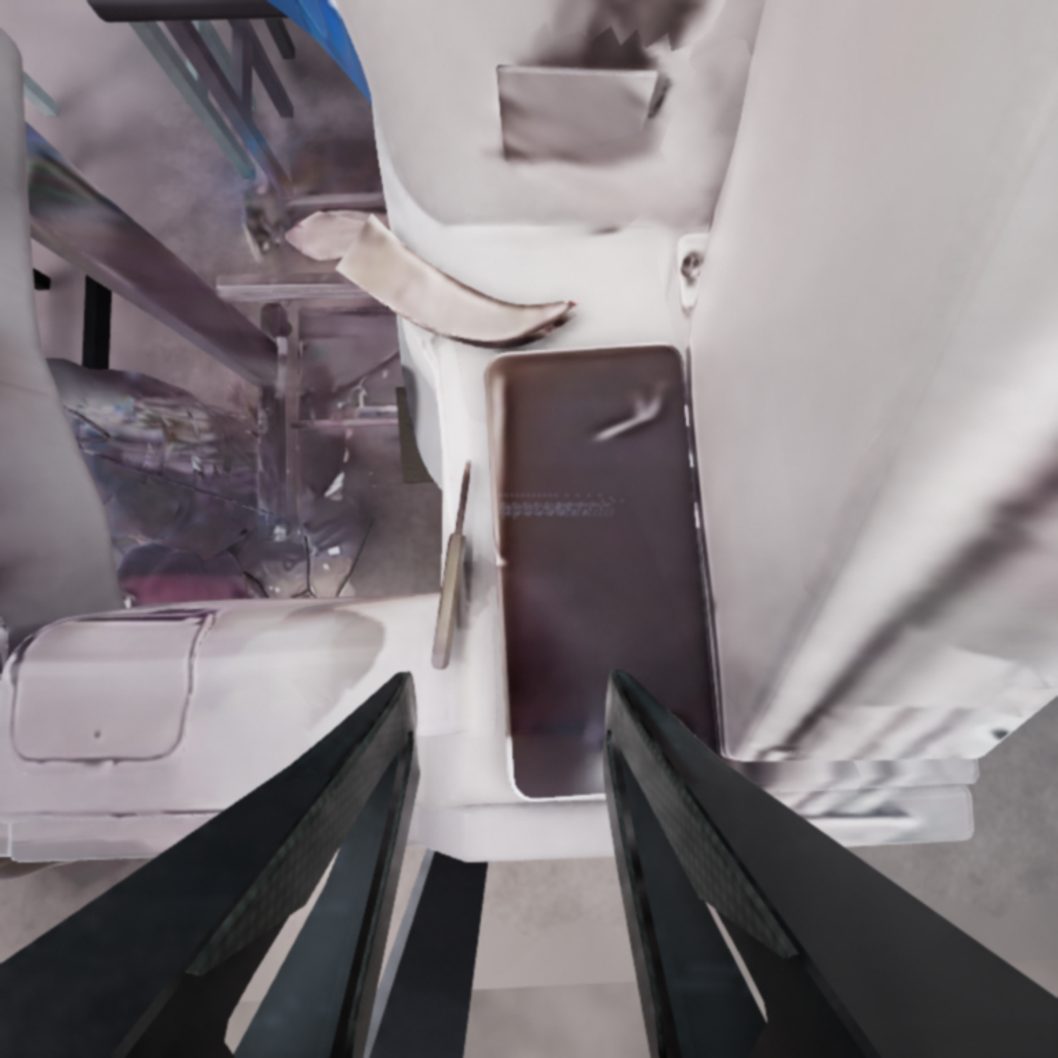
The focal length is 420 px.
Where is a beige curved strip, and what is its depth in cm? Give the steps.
Location: (437, 296)
Opposite edges: (347, 249), (548, 335)
Span in the image = sqrt((548 - 347)^2 + (335 - 249)^2) = 219 px
Real span: about 8.7 cm
Depth = focal length * real span / span in the image = 420 * 8.7 / 219 = 16.7 cm
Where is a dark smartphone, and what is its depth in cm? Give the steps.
Location: (599, 452)
Opposite edges: (496, 578), (702, 564)
Span in the image = sqrt((702 - 496)^2 + (578 - 564)^2) = 206 px
Real span: about 7.5 cm
Depth = focal length * real span / span in the image = 420 * 7.5 / 206 = 15.3 cm
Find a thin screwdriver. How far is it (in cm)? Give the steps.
Location: (449, 590)
Opposite edges: (439, 669), (469, 458)
Span in the image = sqrt((469 - 439)^2 + (669 - 458)^2) = 213 px
Real span: about 7.8 cm
Depth = focal length * real span / span in the image = 420 * 7.8 / 213 = 15.4 cm
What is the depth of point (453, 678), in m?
0.162
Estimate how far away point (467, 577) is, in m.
0.162
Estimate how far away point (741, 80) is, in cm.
11.7
